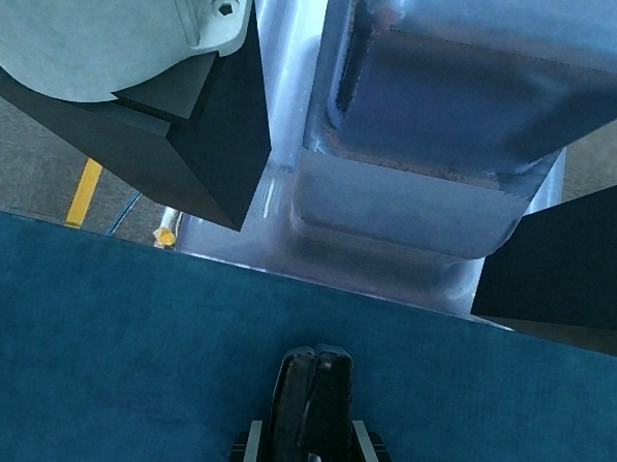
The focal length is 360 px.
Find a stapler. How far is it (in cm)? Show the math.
Pixel: (319, 395)
Endpoints: (270, 414), (352, 414)
Size in the image = 352 − 270 = 82 px
Actual size ≈ 3.6 cm
Distance from the camera = focal length × actual size ÷ size in the image = 360 × 3.6 ÷ 82 = 15.8 cm
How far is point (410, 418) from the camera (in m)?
0.19
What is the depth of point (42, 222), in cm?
20.1
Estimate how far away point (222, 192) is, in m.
0.37
